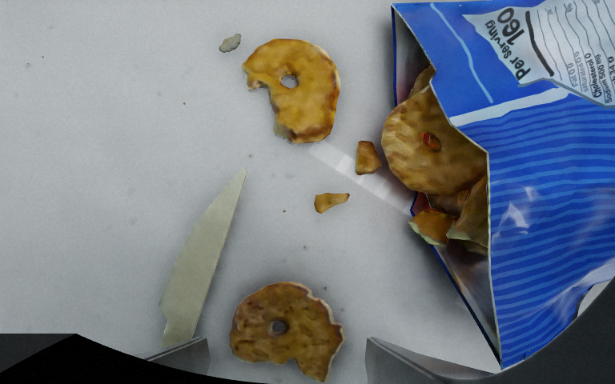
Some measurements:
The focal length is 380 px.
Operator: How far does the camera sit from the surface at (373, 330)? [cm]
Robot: 14.7 cm
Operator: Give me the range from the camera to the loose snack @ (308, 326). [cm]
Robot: 14.1 cm
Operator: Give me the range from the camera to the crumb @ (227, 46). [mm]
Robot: 149 mm
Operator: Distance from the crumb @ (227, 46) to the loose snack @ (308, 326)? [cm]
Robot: 11.3 cm
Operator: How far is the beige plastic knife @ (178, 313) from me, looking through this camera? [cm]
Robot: 14.3 cm
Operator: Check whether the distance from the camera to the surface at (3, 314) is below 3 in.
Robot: No
